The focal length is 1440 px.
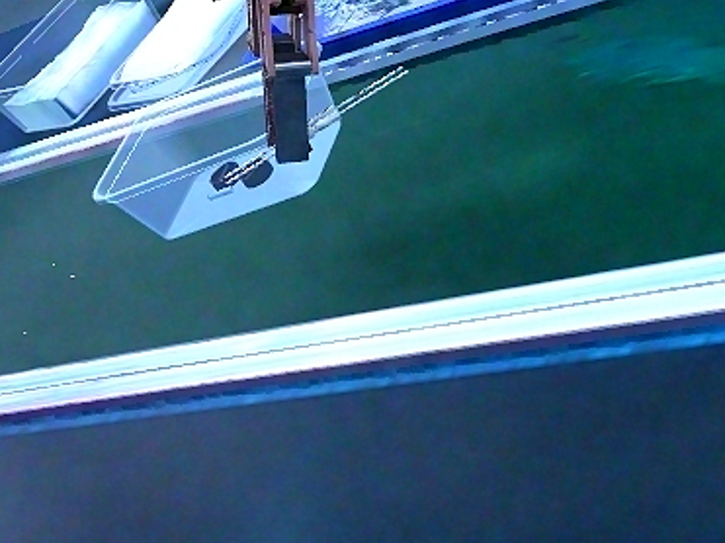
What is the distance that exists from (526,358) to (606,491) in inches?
4.68

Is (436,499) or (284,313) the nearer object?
(436,499)

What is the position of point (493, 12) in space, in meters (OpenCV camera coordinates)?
(0.098, -0.194, 1.073)

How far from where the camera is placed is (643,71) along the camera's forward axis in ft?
2.986

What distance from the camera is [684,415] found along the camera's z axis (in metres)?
0.657

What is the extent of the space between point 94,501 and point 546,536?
34.5cm

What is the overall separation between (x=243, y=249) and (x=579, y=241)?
0.308 meters

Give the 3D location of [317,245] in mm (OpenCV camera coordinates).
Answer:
(-31, -18, 984)

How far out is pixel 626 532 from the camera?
2.053 ft

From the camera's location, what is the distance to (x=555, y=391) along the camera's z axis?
2.365ft

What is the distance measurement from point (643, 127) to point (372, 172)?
225 millimetres

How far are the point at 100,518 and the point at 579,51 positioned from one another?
1.439 ft

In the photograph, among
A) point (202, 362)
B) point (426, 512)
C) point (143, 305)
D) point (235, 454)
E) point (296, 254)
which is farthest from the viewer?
point (143, 305)

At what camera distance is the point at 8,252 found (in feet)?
4.234

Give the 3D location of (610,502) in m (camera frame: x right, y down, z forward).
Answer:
(0.111, 0.104, 0.644)

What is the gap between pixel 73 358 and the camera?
106.5cm

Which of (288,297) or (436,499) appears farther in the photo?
(288,297)

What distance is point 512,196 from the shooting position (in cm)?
88.9

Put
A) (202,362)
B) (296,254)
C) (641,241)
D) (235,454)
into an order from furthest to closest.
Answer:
(296,254) > (202,362) > (235,454) > (641,241)

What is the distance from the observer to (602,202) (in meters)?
0.830

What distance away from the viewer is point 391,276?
90.0 centimetres

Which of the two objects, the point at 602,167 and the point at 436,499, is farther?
the point at 602,167

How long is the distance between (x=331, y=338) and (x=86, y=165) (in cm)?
55.8
